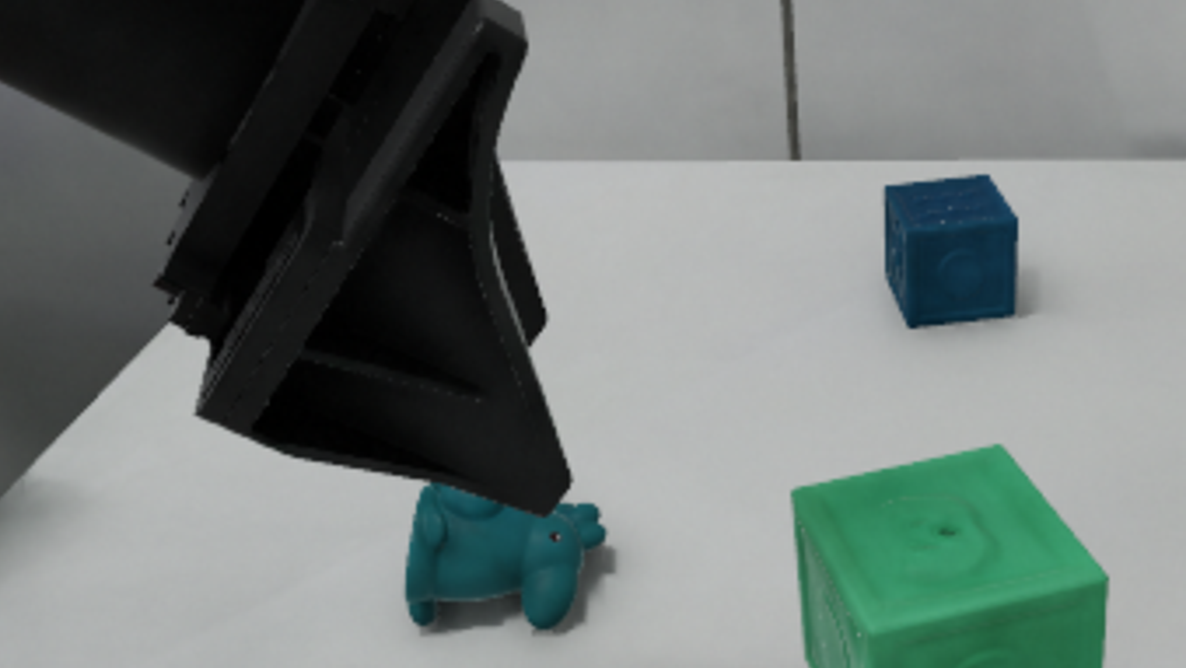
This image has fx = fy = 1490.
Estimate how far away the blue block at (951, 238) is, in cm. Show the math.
Physical size ≈ 7.4 cm
Edge pixels: (951, 178), (951, 324)
Size in the image = 324 - 178 = 146 px
Depth = focal length · physical size / size in the image = 1490 · 7.4 / 146 = 75.5 cm
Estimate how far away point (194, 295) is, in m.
0.302
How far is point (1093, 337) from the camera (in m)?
0.704
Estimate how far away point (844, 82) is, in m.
0.887
